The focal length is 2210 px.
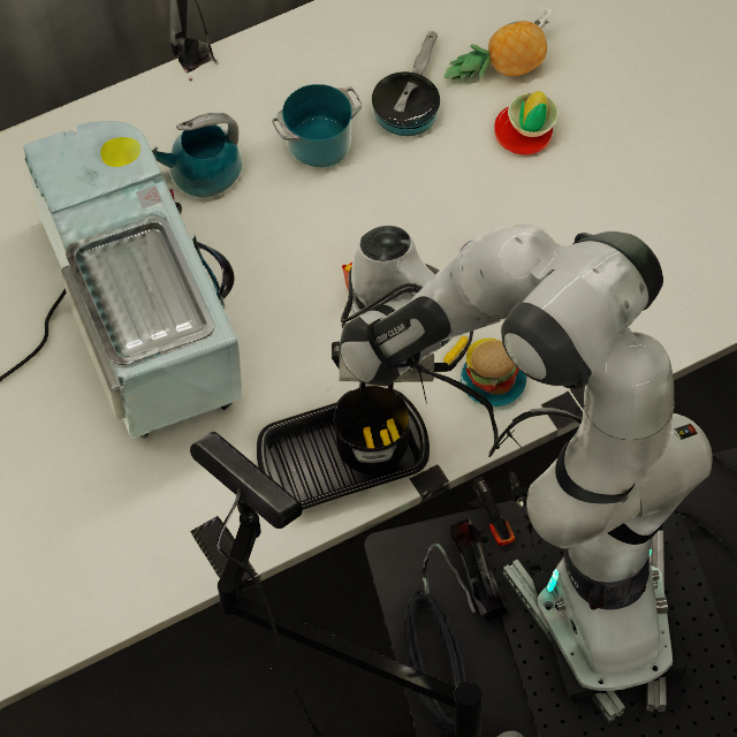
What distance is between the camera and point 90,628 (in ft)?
10.521

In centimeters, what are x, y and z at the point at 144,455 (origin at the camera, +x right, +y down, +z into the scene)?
(-33.9, 13.2, 334.7)

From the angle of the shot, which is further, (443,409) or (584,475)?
(443,409)

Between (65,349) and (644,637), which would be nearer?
(644,637)

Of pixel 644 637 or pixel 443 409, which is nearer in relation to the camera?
pixel 644 637

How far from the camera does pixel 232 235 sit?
354.5 centimetres

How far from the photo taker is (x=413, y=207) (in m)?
3.569

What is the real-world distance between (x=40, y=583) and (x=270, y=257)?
652 millimetres

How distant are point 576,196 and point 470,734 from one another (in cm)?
101.4

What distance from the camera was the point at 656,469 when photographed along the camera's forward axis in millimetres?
2827

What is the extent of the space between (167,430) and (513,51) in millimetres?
866

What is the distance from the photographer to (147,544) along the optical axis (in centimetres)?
327.3

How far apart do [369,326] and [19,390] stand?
0.753 m

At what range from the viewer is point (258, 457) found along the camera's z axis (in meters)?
3.310

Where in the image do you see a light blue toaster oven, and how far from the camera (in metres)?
[104, 168], 3.357 metres

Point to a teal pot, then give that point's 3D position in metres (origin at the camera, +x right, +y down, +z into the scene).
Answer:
(302, 119), at (-0.109, -0.412, 3.652)

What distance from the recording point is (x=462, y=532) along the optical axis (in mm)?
3229

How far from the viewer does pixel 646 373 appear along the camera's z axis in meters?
2.612

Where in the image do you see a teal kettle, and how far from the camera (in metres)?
(204, 159), 3.528 metres

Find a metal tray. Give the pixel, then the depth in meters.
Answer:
(127, 266), 3.279 meters

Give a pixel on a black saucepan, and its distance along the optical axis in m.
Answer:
(356, 409), 3.340 m

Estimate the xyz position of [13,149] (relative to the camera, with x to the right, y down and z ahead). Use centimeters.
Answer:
(-58.4, -36.0, 363.4)

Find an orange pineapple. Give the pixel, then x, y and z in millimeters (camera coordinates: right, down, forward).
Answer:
(515, 38), at (242, -543, 3642)
